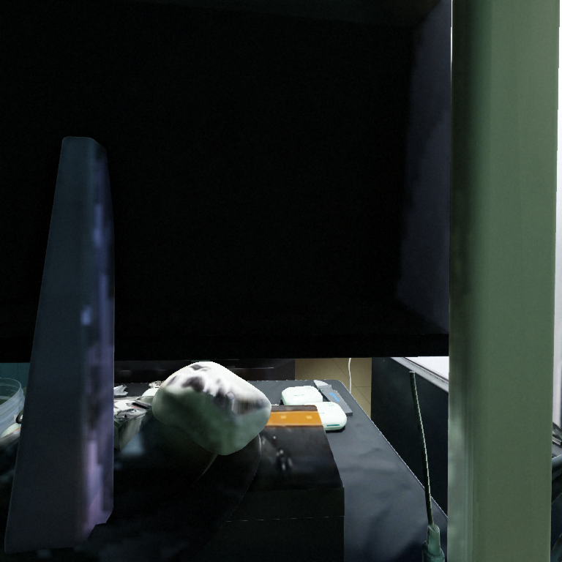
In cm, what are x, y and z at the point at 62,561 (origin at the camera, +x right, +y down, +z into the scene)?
(-9.4, 12.0, 10.7)

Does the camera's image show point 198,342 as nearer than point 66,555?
No

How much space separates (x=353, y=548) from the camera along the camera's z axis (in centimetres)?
18.2

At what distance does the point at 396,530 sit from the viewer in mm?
195

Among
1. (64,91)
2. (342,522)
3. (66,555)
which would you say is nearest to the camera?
(66,555)

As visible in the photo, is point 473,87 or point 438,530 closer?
point 473,87

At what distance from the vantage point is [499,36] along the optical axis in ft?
0.367

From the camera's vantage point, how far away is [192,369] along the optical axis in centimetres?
21.5

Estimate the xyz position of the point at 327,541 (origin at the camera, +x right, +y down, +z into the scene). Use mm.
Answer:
(30, 165, 158)

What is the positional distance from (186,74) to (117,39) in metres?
0.040

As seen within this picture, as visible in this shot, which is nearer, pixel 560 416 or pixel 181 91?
pixel 181 91

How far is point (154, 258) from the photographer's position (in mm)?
148

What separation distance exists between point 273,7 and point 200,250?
0.475 feet

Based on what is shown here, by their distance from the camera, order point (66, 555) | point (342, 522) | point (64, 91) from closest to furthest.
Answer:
point (66, 555), point (64, 91), point (342, 522)

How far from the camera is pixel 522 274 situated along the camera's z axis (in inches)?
4.54

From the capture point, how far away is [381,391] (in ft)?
1.263

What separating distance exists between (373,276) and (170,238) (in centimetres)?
12.8

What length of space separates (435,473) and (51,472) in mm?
331

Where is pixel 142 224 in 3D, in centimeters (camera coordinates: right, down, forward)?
(-8.1, -3.3, 14.6)

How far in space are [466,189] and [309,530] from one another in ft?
0.711

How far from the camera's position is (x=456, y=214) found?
0.124 metres

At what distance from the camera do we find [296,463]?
0.177 meters

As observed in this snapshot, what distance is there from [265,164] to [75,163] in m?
0.099
